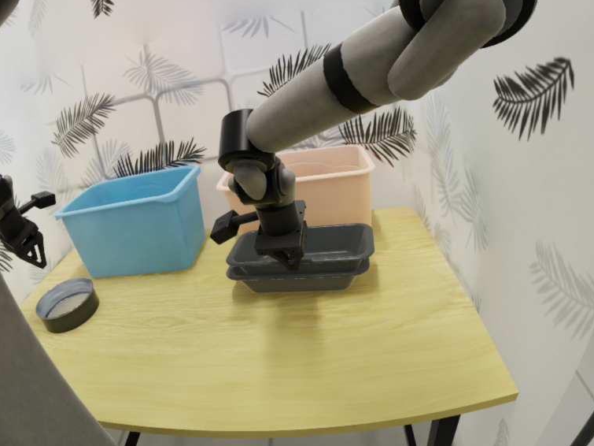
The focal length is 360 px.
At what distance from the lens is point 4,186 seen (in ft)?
1.560

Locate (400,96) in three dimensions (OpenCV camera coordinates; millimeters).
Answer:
(72, -90, 238)

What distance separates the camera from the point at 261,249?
499mm

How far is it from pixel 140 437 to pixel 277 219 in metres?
1.198

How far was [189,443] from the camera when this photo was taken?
3.647 ft

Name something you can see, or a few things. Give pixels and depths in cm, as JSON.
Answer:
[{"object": "shallow round container", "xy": [75, 298], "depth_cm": 70.9}, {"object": "dark grey loaf pan", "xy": [281, 280], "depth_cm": 62.0}, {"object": "blue storage bin", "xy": [119, 236], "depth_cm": 72.1}]

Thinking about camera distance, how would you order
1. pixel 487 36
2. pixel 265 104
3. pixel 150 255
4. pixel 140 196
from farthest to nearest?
pixel 140 196
pixel 150 255
pixel 265 104
pixel 487 36

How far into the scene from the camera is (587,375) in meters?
0.999

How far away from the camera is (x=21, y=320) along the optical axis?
18.4 centimetres

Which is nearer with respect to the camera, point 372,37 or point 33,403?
point 33,403

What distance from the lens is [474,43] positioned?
0.555 feet

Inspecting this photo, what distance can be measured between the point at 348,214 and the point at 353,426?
421 mm

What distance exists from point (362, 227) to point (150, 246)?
0.442 m

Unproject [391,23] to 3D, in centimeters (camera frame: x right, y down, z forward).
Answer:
(6.4, -14.1, 22.2)

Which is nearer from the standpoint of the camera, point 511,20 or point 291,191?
point 511,20

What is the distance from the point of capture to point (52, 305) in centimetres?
68.3

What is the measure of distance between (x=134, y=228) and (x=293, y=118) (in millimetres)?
535

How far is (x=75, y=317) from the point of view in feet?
2.005
